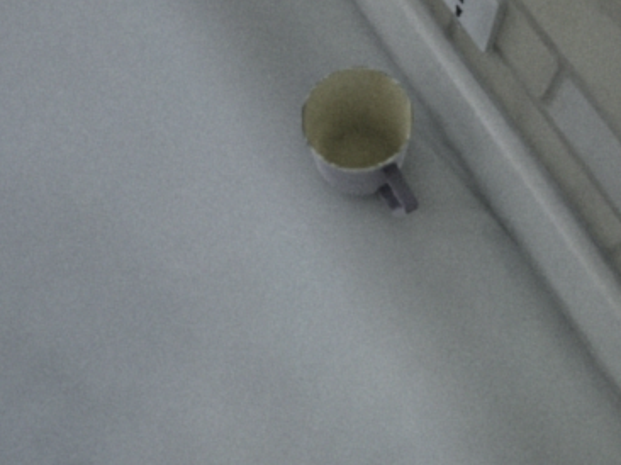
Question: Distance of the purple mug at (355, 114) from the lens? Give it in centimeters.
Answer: From the lens, the purple mug at (355, 114) is about 64.3 centimeters away.

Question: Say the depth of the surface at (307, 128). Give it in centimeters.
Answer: The surface at (307, 128) sits 57.8 centimeters from the camera.

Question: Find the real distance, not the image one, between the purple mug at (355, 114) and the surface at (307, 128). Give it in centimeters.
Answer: The distance of the purple mug at (355, 114) from the surface at (307, 128) is about 8.2 centimeters.

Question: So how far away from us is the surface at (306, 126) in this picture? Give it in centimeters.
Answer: From the lens, the surface at (306, 126) is about 56.9 centimeters away.

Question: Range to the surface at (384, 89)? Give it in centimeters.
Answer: The camera's distance to the surface at (384, 89) comes out to 58.4 centimeters.

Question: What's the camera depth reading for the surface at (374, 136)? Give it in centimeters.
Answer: Measured from the camera, the surface at (374, 136) is 65.2 centimeters away.

